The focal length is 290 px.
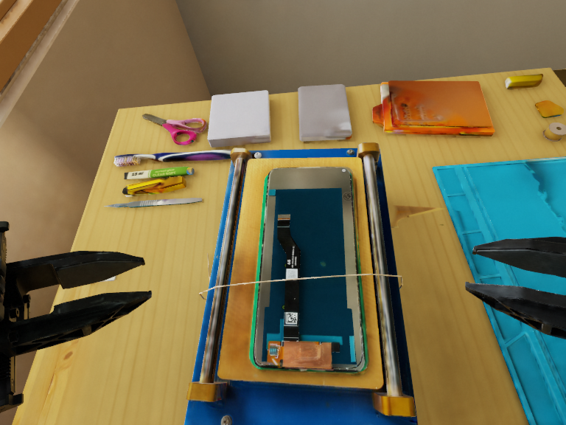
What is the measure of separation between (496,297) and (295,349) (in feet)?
0.410

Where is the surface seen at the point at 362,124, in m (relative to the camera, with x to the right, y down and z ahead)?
(0.121, -0.135, 0.447)

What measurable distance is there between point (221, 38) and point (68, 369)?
54.24 inches

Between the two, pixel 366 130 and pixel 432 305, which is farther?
pixel 366 130

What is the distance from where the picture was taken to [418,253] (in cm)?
34.2

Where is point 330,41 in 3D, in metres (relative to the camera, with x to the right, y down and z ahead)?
(0.219, -0.785, 1.347)

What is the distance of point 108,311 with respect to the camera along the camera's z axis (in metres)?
0.184

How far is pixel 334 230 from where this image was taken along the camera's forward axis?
0.236 metres

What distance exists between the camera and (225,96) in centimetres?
47.2

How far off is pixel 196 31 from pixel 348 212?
137.4 cm

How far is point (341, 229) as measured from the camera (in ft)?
0.772

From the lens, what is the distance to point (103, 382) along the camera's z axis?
0.987 ft

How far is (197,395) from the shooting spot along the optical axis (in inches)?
7.45

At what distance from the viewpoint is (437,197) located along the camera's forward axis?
0.376m

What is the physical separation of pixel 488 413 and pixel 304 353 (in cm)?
20.5

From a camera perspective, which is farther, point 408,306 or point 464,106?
point 464,106

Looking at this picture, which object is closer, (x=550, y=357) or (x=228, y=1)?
(x=550, y=357)
